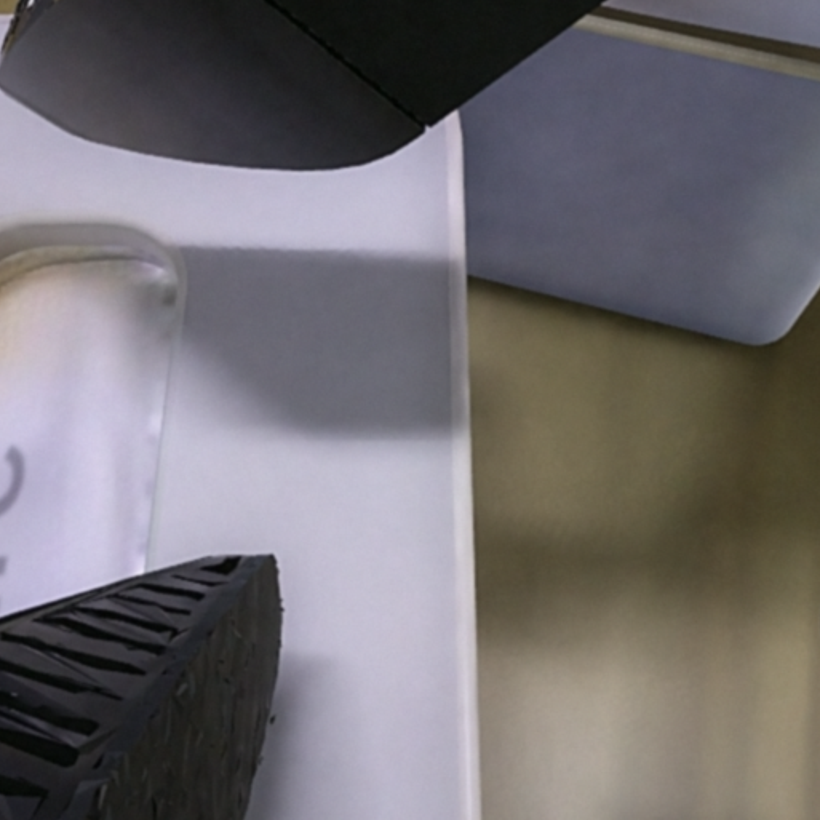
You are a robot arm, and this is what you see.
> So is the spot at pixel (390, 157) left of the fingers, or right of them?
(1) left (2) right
1
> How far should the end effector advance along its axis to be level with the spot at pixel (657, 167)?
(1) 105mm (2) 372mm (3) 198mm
1
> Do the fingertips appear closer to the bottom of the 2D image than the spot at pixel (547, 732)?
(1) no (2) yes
1
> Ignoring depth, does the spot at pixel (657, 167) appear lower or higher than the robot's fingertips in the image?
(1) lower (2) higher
2
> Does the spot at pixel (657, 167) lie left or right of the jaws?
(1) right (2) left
1
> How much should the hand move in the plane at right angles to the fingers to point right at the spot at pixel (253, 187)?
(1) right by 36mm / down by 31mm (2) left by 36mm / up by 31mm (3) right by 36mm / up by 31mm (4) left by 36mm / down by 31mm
2
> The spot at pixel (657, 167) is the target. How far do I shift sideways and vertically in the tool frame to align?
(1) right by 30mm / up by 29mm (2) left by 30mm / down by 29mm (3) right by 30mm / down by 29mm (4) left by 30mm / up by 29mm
1
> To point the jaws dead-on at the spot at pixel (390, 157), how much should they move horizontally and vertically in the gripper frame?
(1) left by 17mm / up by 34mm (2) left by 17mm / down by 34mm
1
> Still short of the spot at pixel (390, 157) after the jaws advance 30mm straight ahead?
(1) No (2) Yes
2
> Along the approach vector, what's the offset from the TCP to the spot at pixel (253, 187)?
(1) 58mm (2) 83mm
1
